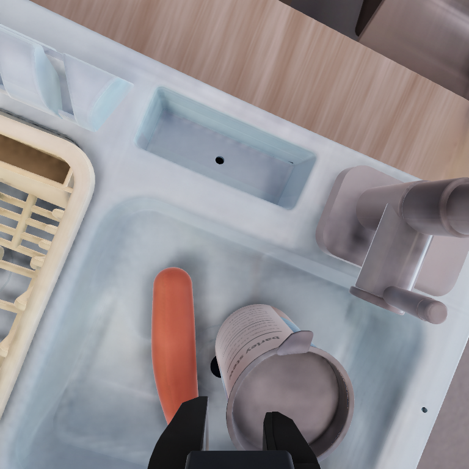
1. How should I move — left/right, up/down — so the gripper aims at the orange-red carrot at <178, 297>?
Move 3.5cm to the left and 4.8cm up to align with the orange-red carrot.
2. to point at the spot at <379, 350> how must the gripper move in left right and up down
I'd say 10.0cm to the right and 0.5cm up.
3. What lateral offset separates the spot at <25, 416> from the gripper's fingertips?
Close to 11.2cm to the left.
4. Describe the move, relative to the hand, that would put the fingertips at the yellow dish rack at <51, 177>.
The yellow dish rack is 10.9cm to the left, 12.2cm up and 5.6cm forward.
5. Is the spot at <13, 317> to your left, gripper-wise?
yes
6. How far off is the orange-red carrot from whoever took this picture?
The depth is 21.7cm.
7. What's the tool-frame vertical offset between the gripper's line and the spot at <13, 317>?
Shift 3.2cm up to line up.
